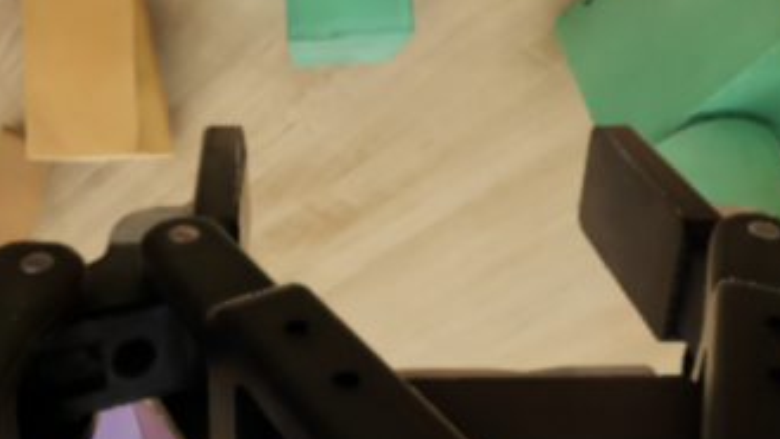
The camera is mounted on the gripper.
The approach depth from the fingertips to the orange triangle block at pixel [96, 48] is about 0.12 metres.
From the hand's current position, the orange triangle block at pixel [96, 48] is to the left.
